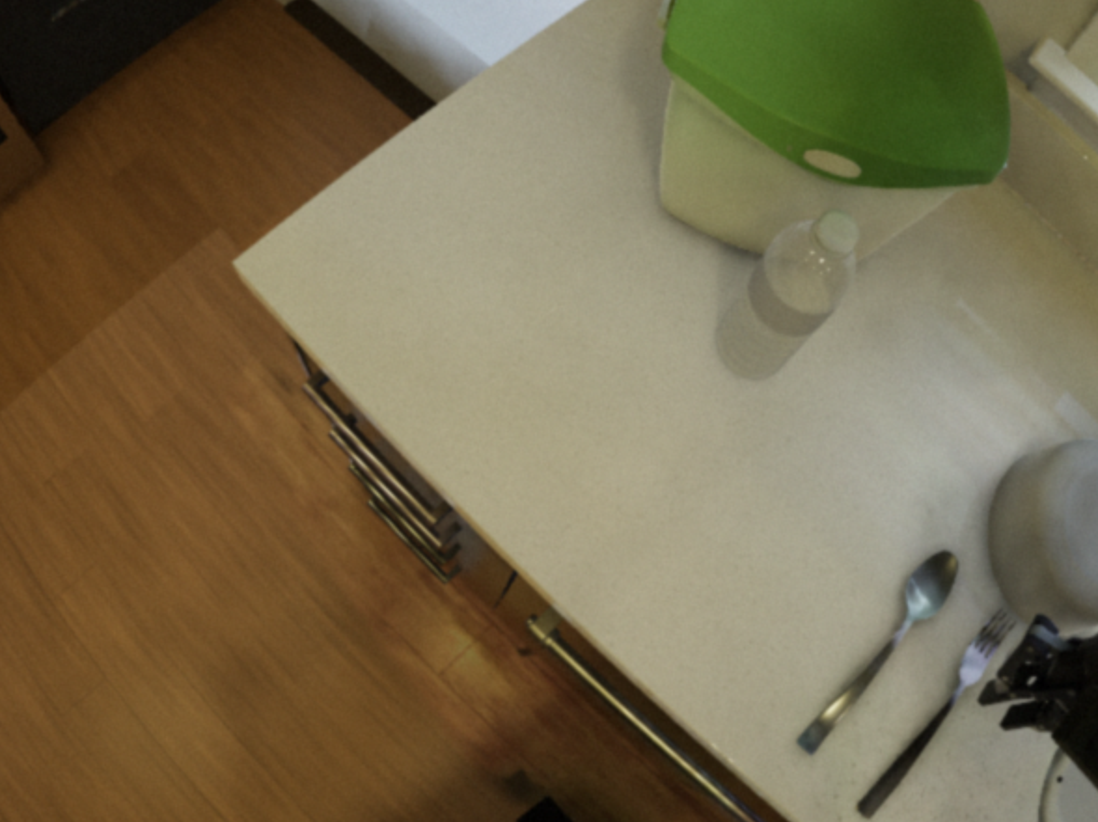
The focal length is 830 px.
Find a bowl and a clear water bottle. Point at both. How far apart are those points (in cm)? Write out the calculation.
Bowl: at (1085, 541), depth ≈ 54.7 cm
Clear water bottle: at (774, 304), depth ≈ 55.5 cm
Difference across the image ≈ 34.6 cm
Depth difference = 55.5 − 54.7 = 0.8 cm
Total distance = √(difference across the image² + depth difference²) = √(34.6² + 0.8²) = 34.6 cm
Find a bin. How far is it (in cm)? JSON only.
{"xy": [845, 68], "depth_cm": 52.6}
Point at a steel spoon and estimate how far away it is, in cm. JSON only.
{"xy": [927, 580], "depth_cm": 59.7}
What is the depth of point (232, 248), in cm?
170.8
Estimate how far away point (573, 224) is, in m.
0.721
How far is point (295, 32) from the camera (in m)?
1.973
